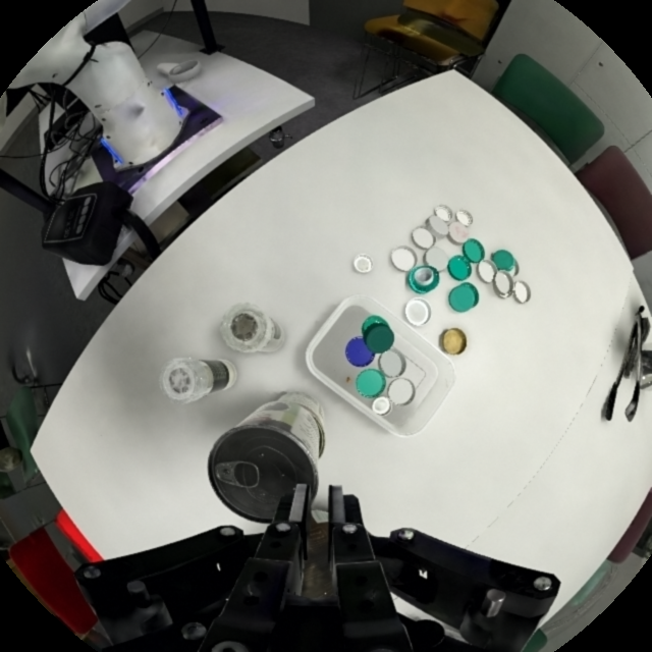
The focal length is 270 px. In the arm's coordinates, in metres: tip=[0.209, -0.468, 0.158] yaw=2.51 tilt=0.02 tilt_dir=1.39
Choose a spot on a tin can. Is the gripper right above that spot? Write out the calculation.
Tin can: pixel (247, 478)
Going straight down, the gripper lands at: (321, 429)
Offset right in the picture ≈ -0.049 m
Offset up in the picture ≈ -0.010 m
Picture right, in the arm's axes = (cos(yaw), sin(yaw)) = (cos(2.51), sin(2.51)) = (-0.807, 0.590)
Picture up, in the arm's axes = (-sin(yaw), cos(yaw)) = (-0.590, -0.807)
Move = offset right × picture right + offset up × picture up = -0.049 × (-0.807, 0.590) + (-0.010) × (-0.590, -0.807) = (0.045, -0.021) m
Goal = tip + move = (0.209, -0.468) + (0.045, -0.021) = (0.254, -0.489) m
Distance to move = √(0.045² + (-0.021)²) = 0.050 m
Lined up (within 0.02 m)? 0.050 ≥ 0.02, so no
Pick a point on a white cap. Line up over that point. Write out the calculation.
White cap: pixel (400, 392)
Going straight down, the gripper lands at: (321, 429)
Offset right in the picture ≈ 0.111 m
Offset up in the picture ≈ 0.021 m
Picture right, in the arm's axes = (cos(yaw), sin(yaw)) = (cos(2.51), sin(2.51)) = (-0.807, 0.590)
Picture up, in the arm's axes = (-sin(yaw), cos(yaw)) = (-0.590, -0.807)
Move = offset right × picture right + offset up × picture up = 0.111 × (-0.807, 0.590) + 0.021 × (-0.590, -0.807) = (-0.102, 0.049) m
Goal = tip + move = (0.209, -0.468) + (-0.102, 0.049) = (0.107, -0.419) m
Distance to move = √((-0.102)² + 0.049²) = 0.113 m
Lined up to begin with (within 0.02 m)? 0.113 ≥ 0.02, so no
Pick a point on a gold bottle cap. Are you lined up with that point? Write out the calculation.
Gold bottle cap: pixel (454, 347)
Going straight down, the gripper lands at: (321, 429)
Offset right in the picture ≈ 0.200 m
Offset up in the picture ≈ 0.083 m
Picture right, in the arm's axes = (cos(yaw), sin(yaw)) = (cos(2.51), sin(2.51)) = (-0.807, 0.590)
Picture up, in the arm's axes = (-sin(yaw), cos(yaw)) = (-0.590, -0.807)
Move = offset right × picture right + offset up × picture up = 0.200 × (-0.807, 0.590) + 0.083 × (-0.590, -0.807) = (-0.210, 0.051) m
Goal = tip + move = (0.209, -0.468) + (-0.210, 0.051) = (-0.001, -0.417) m
Distance to move = √((-0.210)² + 0.051²) = 0.216 m
Lined up (within 0.02 m)? 0.216 ≥ 0.02, so no
